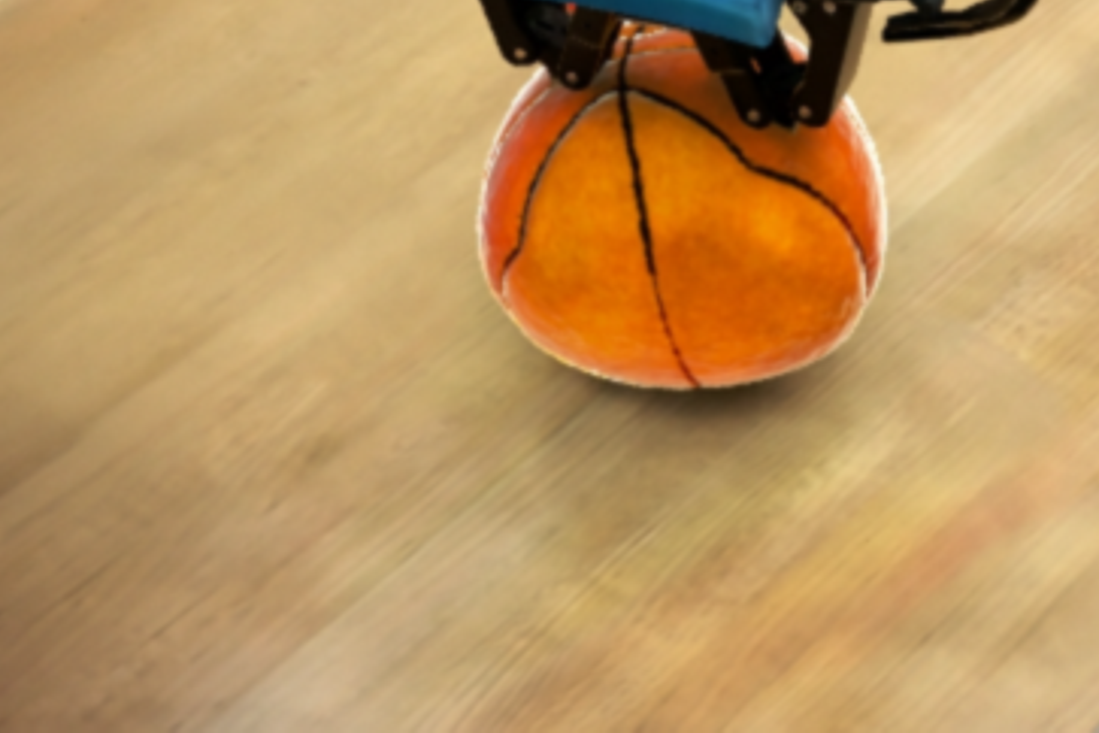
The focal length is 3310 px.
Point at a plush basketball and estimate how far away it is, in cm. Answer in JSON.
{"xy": [716, 219], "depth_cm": 105.6}
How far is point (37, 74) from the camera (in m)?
1.300
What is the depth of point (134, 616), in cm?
109.7
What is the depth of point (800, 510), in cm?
111.5
